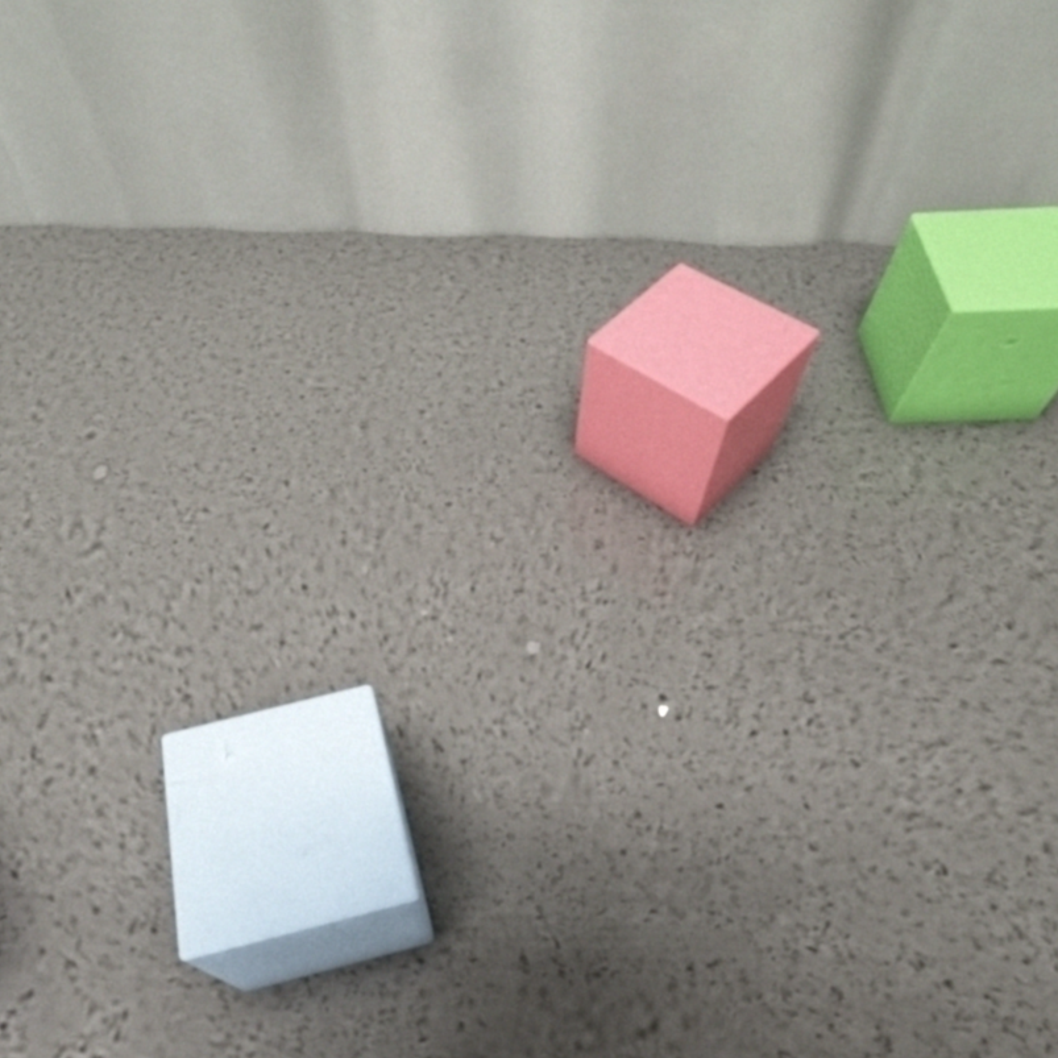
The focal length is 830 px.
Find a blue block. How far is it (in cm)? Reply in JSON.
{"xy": [293, 837], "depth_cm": 19.6}
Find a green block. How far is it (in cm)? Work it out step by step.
Position in the image: (1027, 305)
Endpoints: (977, 210), (983, 420)
Apparent size = √((983 - 977)² + (420 - 210)²) = 210 px
True size ≈ 7.4 cm
Depth = focal length × true size / apparent size = 830 × 7.4 / 210 = 29.2 cm
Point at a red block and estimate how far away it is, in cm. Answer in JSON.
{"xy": [704, 419], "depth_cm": 26.1}
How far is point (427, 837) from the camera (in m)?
0.25
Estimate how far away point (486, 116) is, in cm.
34.7
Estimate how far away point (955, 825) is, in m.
0.24
